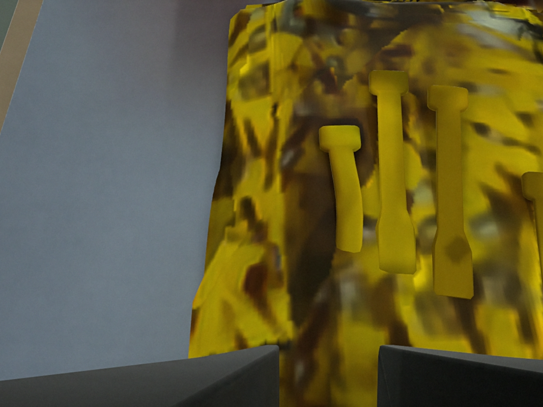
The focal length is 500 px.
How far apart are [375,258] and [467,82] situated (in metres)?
0.070

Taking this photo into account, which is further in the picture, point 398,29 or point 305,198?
point 398,29

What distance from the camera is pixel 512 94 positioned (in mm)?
145

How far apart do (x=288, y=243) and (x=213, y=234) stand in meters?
0.029

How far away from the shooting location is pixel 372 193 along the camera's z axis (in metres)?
0.124

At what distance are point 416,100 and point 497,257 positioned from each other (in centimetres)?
5.3

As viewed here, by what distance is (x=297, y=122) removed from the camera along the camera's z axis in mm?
139

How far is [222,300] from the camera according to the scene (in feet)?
0.407

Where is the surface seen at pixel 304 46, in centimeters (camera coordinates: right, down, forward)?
(1.1, -5.0, 15.7)

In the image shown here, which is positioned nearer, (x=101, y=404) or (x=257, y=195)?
(x=101, y=404)

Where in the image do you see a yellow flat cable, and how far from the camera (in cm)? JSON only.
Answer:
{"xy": [394, 238], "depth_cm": 11.5}

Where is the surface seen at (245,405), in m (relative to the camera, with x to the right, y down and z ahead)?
(-0.002, 0.015, 0.037)

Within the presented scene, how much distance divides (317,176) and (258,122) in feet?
0.100

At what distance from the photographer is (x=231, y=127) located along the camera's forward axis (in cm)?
15.1

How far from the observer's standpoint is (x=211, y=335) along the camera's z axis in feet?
0.404

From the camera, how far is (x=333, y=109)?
0.466 ft

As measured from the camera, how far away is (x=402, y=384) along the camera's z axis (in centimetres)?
6.5

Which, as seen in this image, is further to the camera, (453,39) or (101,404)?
(453,39)
